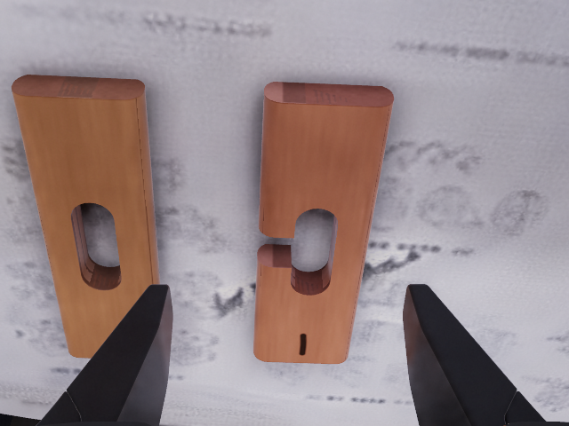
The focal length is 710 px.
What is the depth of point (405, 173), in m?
0.176
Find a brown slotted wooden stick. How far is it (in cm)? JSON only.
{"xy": [84, 125], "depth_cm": 15.6}
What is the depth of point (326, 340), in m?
0.203
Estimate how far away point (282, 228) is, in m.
0.176
